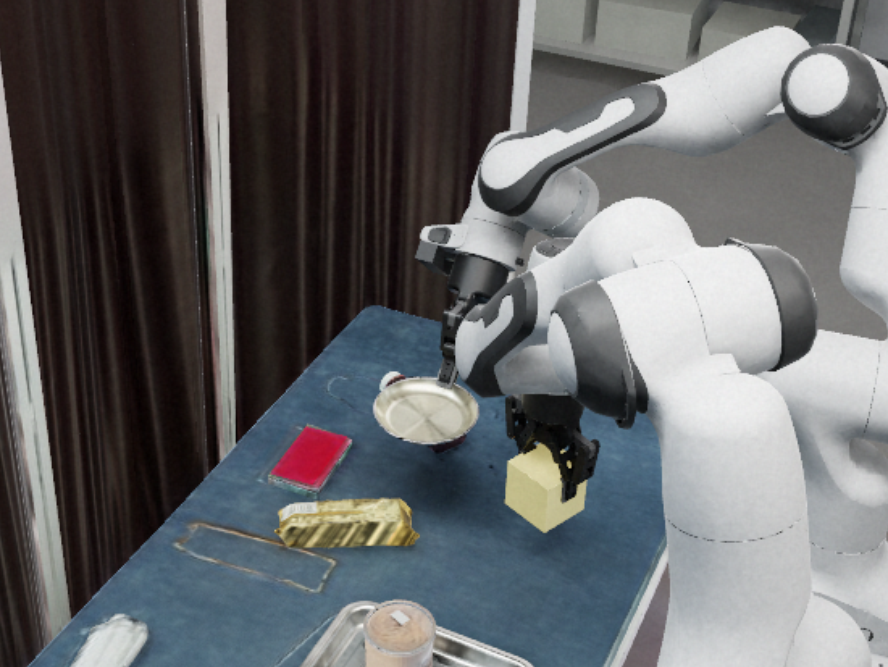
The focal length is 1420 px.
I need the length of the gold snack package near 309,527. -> approximately 0.17m
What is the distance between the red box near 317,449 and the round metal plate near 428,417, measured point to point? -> approximately 0.21m
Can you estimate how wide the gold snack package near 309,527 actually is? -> approximately 0.06m
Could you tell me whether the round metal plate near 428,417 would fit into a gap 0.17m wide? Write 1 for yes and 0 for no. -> 1
